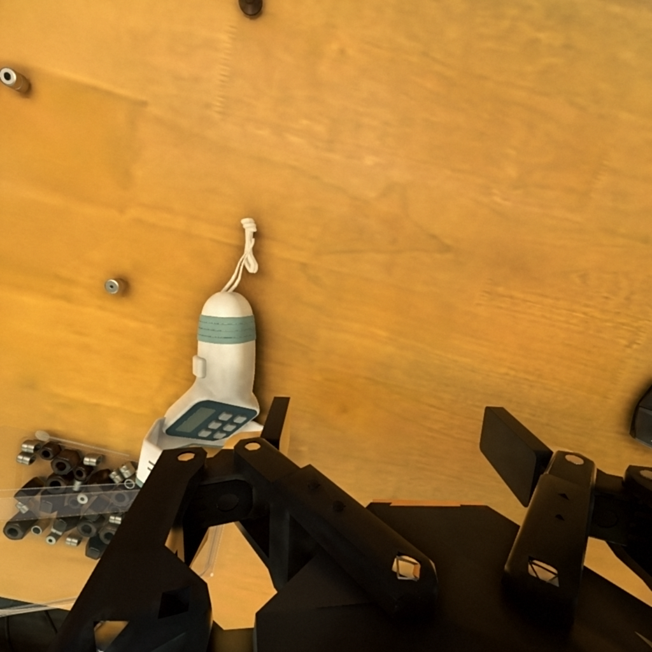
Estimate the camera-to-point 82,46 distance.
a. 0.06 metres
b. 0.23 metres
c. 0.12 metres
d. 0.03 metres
b. 0.23 metres

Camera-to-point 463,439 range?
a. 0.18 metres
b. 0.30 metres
b. 0.30 metres

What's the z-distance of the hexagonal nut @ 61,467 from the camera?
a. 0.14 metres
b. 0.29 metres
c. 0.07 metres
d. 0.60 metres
b. 0.29 metres

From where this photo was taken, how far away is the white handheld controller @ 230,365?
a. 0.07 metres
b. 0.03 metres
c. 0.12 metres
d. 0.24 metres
d. 0.24 metres

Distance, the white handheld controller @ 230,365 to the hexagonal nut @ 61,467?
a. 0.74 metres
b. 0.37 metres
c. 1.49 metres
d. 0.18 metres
d. 0.18 metres

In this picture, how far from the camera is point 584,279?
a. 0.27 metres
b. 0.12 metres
a. 0.27 metres

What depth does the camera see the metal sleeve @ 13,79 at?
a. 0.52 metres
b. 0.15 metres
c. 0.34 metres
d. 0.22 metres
d. 0.22 metres

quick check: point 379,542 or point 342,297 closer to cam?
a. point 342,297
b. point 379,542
b. point 379,542

